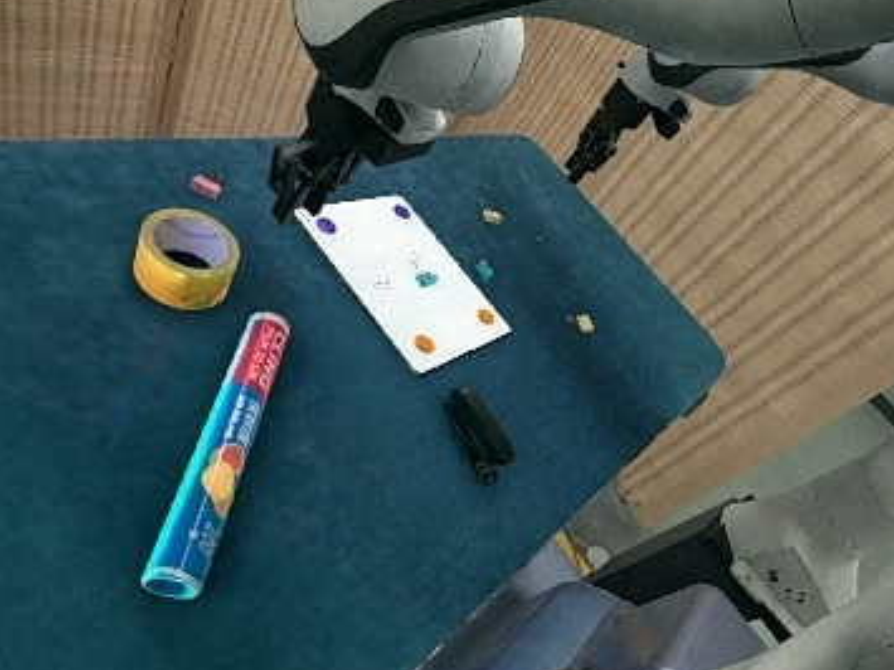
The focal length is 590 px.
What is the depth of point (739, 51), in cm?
30.0
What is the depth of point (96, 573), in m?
0.460
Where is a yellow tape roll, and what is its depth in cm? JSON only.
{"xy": [182, 288], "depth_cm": 61.2}
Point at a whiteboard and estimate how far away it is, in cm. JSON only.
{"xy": [406, 303], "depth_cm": 82.0}
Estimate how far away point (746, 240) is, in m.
1.543
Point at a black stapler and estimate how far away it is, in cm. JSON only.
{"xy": [474, 437], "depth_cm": 71.4}
